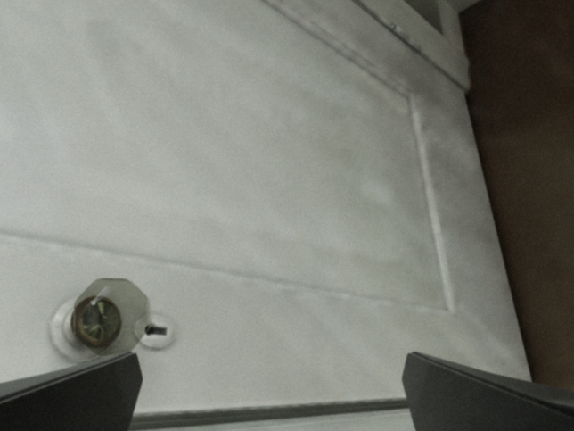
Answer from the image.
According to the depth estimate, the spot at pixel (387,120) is 87.1 centimeters from the camera.
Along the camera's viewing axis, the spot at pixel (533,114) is 105.5 centimeters out.
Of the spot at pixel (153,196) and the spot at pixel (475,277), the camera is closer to the spot at pixel (153,196).
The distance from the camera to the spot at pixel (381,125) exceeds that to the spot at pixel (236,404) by 41.6 centimeters.
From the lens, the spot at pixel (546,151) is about 101.6 centimeters away.
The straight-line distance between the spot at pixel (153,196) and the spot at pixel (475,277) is 66.7 centimeters.
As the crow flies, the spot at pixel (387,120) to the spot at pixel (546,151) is 40.3 centimeters.
